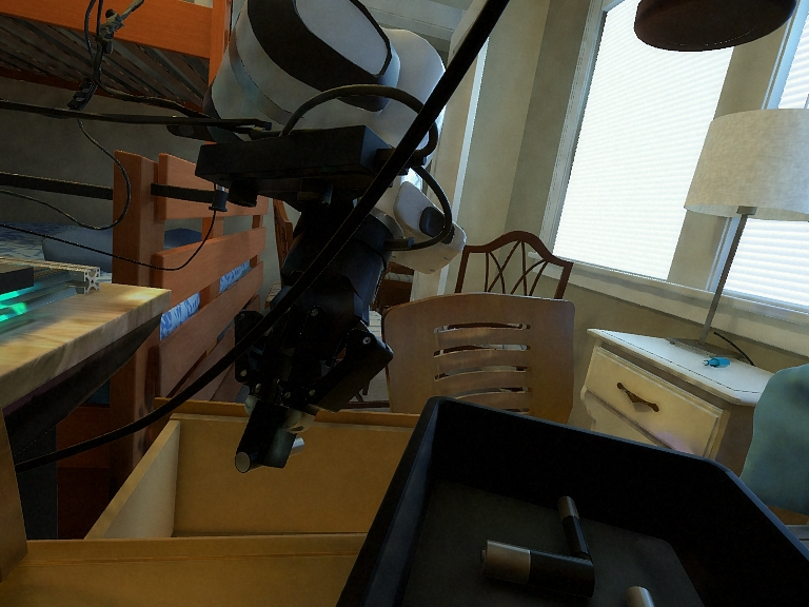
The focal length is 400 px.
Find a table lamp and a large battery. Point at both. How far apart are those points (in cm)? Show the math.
Table lamp: at (752, 182), depth: about 95.9 cm
Large battery: at (568, 571), depth: about 17.8 cm
Offset in the image plane: about 85.9 cm
Depth offset = 95.9 - 17.8 = 78.1 cm
Distance = sqrt(offset in the image plane^2 + depth offset^2) = sqrt(85.9^2 + 78.1^2) = 116.1 cm
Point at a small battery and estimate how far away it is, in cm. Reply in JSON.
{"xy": [576, 540], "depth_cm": 20.1}
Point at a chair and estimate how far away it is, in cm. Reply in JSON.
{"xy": [550, 384], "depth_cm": 74.9}
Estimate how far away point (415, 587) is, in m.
0.172
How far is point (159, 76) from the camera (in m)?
1.623
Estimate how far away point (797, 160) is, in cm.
91.8
